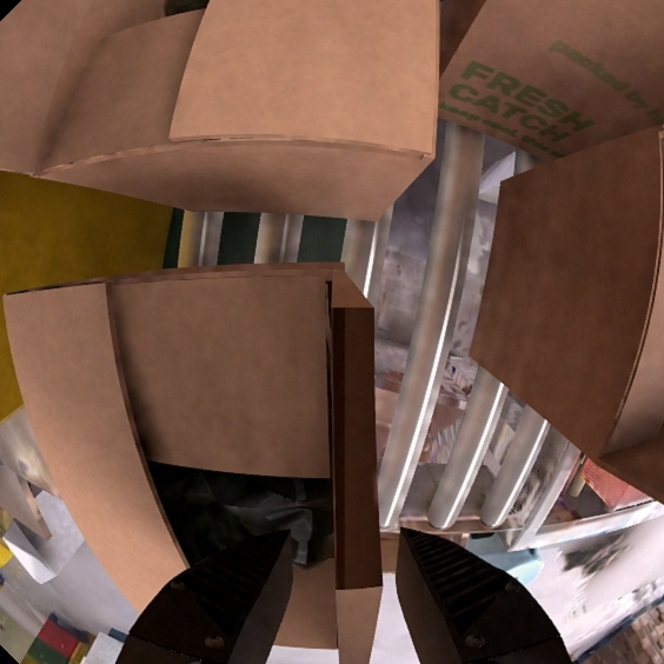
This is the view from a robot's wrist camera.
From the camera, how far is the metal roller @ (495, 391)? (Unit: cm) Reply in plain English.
About 19.7 cm.

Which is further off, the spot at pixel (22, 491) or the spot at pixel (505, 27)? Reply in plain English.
That's the spot at pixel (22, 491).

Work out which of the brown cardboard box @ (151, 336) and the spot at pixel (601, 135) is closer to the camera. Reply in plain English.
Closer: the brown cardboard box @ (151, 336)

